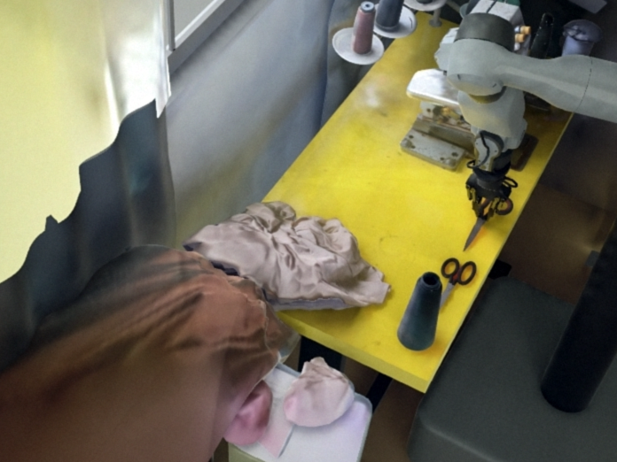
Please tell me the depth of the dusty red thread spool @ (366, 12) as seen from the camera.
The camera is 2.12 m from the dusty red thread spool @ (366, 12).
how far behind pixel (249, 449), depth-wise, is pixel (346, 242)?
Something like 0.27 m.
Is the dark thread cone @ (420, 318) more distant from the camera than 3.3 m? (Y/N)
N.
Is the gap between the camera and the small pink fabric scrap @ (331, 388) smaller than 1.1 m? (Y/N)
N.
